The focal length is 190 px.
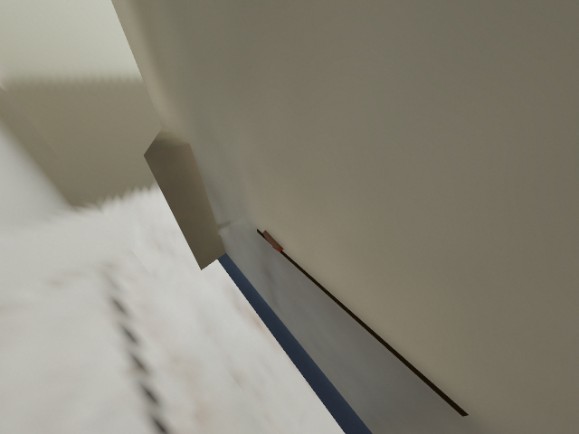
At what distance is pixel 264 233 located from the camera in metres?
0.836
